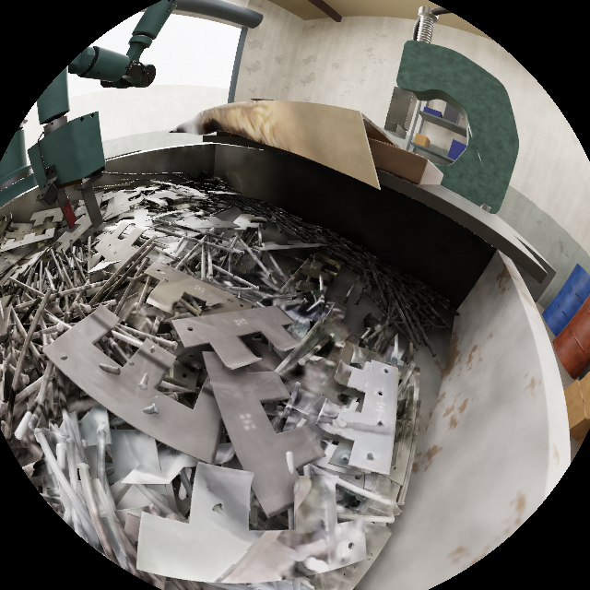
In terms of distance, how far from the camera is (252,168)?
411 millimetres

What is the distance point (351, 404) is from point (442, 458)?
0.08m

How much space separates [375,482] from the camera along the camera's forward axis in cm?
9.4

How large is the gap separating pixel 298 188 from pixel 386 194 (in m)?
0.16

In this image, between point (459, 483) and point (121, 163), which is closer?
point (459, 483)

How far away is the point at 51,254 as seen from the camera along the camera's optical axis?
148mm

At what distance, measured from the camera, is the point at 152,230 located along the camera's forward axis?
235mm

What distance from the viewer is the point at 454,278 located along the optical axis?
0.868 feet

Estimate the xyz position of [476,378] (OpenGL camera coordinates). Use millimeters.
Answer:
(141, -65, -124)

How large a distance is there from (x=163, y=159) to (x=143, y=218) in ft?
0.73

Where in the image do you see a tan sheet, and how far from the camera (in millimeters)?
[300,124], 139 millimeters

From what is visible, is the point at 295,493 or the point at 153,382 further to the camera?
the point at 153,382

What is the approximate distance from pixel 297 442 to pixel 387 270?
0.828ft

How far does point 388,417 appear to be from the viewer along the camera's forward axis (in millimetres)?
125

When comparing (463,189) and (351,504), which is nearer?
(351,504)

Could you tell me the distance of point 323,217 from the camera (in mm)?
366

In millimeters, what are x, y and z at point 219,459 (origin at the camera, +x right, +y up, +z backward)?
(-36, -79, -83)

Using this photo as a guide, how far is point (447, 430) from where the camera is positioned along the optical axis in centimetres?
11.5
